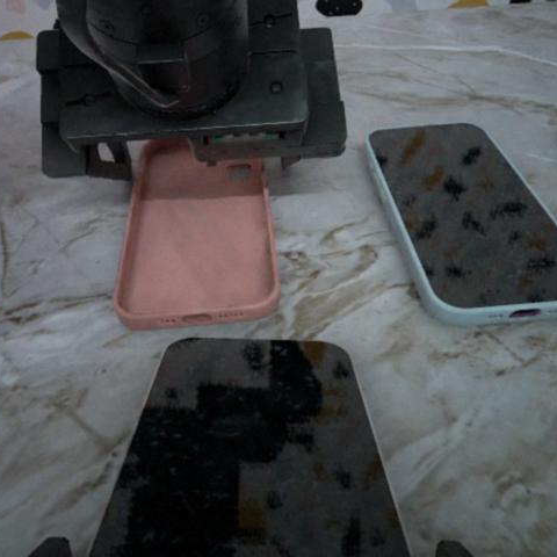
Sideways distance, fingertips to the pink phone case @ (x=188, y=259)?
=> Left by 3.6 cm
Estimate the left/right move needed to align the gripper with the light blue phone case @ (x=460, y=313).
=> Right by 8.1 cm
Estimate how far from the lens the pink phone case @ (x=188, y=259) is.
=> 23.8 cm
Forward gap along the gripper's pointing direction between gripper tips and the light blue phone case @ (x=460, y=313)?
=> 11.0 cm
